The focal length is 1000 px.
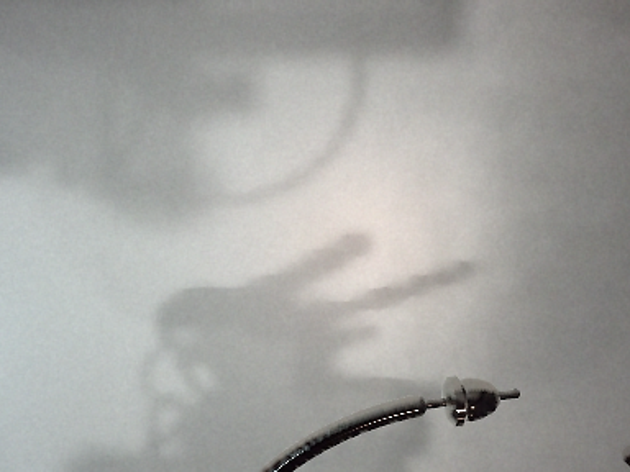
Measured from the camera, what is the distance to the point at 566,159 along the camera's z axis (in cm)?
21.5

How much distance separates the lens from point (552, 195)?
0.726 ft

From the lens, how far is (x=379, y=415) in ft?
0.30

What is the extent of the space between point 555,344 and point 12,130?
0.14 m

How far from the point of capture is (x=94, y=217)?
216 mm

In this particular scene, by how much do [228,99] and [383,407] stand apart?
119mm

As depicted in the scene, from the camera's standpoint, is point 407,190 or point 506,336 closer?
point 407,190

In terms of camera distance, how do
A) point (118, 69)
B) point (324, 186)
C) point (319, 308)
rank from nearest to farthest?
point (118, 69)
point (324, 186)
point (319, 308)

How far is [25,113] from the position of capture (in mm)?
198

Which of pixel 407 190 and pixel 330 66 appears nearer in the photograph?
pixel 330 66

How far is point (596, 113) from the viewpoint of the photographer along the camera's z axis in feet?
0.68

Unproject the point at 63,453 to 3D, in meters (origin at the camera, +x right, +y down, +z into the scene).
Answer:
(-0.067, 0.058, 0.264)

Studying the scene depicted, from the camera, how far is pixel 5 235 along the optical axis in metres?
0.22

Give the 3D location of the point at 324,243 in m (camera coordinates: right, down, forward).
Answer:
(0.002, 0.002, 0.225)

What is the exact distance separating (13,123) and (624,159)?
12.9cm

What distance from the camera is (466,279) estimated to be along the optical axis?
23.5 cm

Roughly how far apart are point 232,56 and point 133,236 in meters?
0.05
